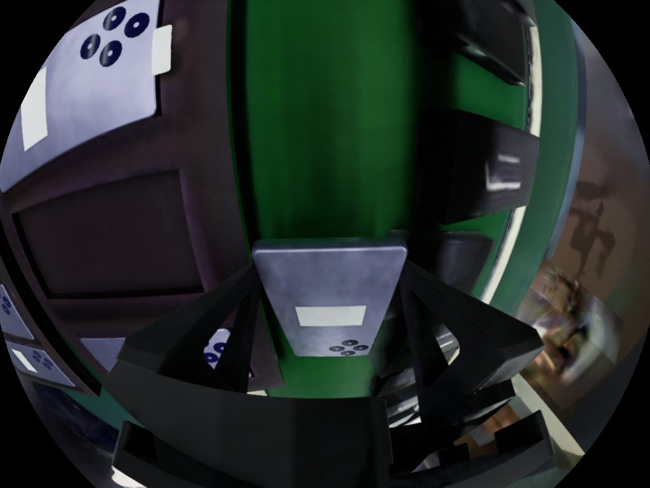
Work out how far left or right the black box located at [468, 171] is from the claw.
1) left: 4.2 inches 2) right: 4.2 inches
2
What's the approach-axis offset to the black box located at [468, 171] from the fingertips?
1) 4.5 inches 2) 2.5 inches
2
